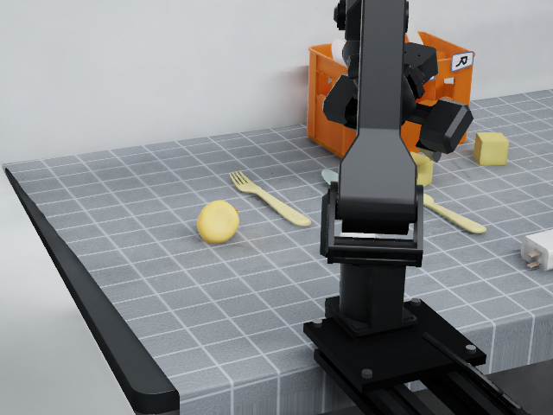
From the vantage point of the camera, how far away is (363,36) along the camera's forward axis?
105.3 centimetres

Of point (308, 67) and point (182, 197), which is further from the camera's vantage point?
point (308, 67)

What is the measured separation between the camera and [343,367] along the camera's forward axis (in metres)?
1.02

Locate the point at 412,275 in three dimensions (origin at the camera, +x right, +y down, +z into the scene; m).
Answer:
(0.147, 0.073, 1.288)

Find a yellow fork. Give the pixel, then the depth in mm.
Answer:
(301, 222), 1396 mm

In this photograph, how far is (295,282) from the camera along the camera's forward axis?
4.160ft

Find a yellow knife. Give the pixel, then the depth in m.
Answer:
[445, 213], 1.426 m

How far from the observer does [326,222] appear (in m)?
1.06

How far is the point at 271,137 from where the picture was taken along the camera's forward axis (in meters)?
1.67

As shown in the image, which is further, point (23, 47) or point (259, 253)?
point (23, 47)

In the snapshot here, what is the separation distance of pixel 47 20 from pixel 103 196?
9.52 inches

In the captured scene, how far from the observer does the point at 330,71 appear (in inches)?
62.06

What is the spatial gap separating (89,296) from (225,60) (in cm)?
51.0

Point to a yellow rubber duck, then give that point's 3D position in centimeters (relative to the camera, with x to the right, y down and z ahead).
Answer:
[209,224], at (-7.5, 1.9, 134.2)

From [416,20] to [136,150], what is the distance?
1.492 feet

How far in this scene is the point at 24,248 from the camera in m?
1.26

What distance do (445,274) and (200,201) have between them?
33.1 centimetres

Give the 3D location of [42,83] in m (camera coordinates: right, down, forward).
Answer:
(-0.303, -0.161, 1.541)

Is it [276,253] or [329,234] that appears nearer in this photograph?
[329,234]

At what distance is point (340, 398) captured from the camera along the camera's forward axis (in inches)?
45.20
